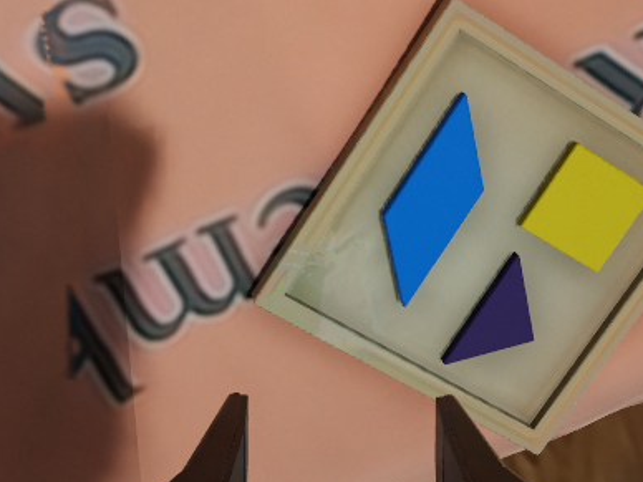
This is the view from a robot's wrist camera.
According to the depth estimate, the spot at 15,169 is 32.8 cm from the camera.
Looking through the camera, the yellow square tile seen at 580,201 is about 34.9 cm away.
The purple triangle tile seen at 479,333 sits 35.8 cm from the camera.
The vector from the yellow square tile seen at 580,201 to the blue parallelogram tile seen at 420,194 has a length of 4.9 cm.
